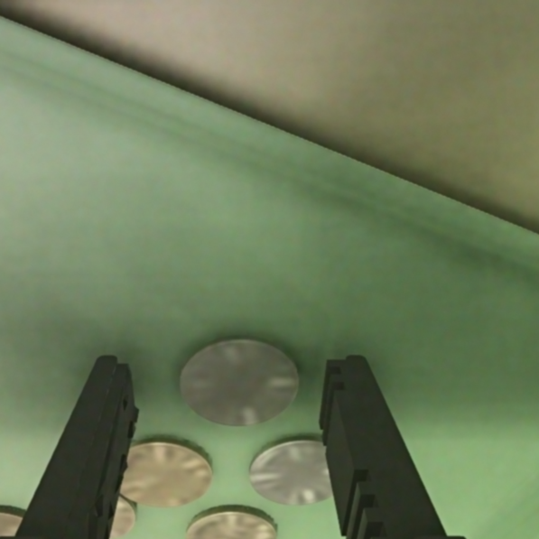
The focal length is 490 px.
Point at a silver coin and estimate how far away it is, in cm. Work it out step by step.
Position in the image: (226, 377)
Edge pixels: (179, 380), (298, 380)
Size in the image = 298 - 179 = 119 px
Actual size ≈ 2.4 cm
Depth = focal length × actual size / size in the image = 490 × 2.4 / 119 = 9.9 cm
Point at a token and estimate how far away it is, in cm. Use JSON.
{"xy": [162, 460], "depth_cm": 11.2}
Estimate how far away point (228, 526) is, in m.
0.13
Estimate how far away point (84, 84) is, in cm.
6.4
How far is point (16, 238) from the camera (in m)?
0.08
